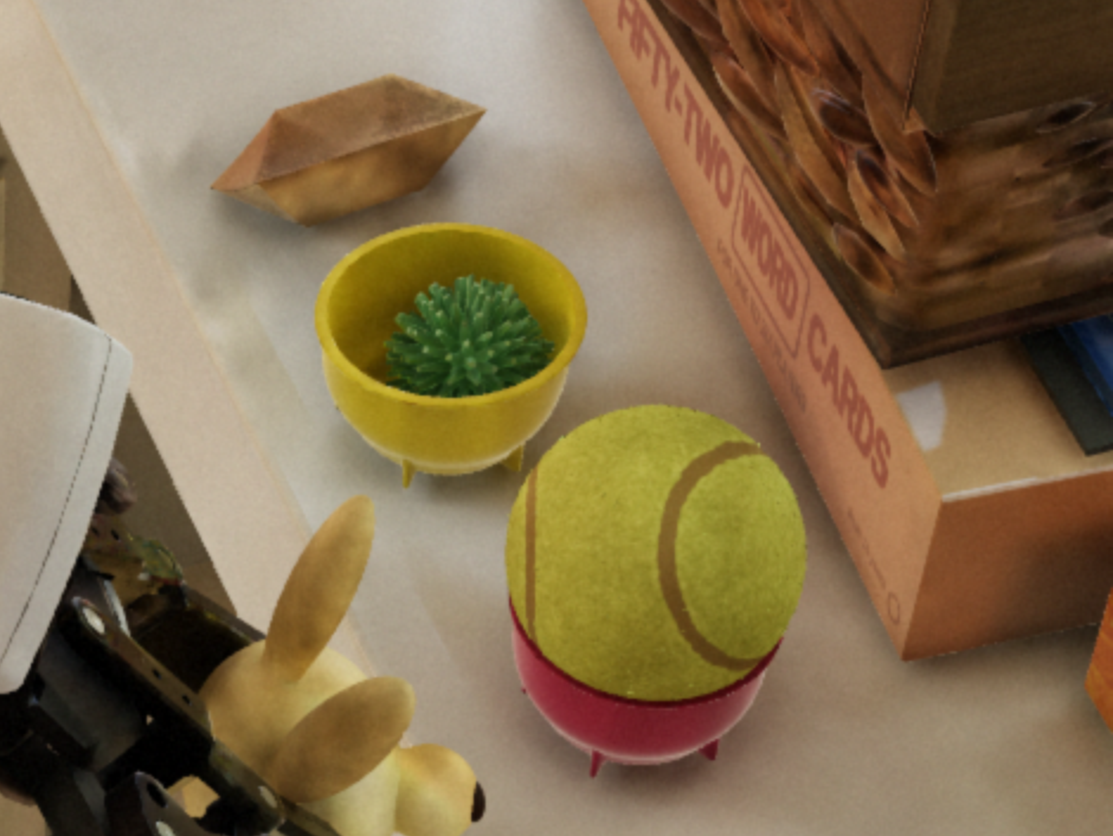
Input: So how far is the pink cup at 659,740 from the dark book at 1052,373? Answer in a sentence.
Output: The estimated distance from the dark book at 1052,373 to the pink cup at 659,740 is 4.8 inches.
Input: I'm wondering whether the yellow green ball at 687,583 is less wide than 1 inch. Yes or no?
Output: No.
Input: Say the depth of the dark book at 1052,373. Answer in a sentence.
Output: The dark book at 1052,373 is at a depth of 43.3 inches.
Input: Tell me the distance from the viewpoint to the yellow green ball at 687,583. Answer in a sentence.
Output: The yellow green ball at 687,583 is at a depth of 40.9 inches.
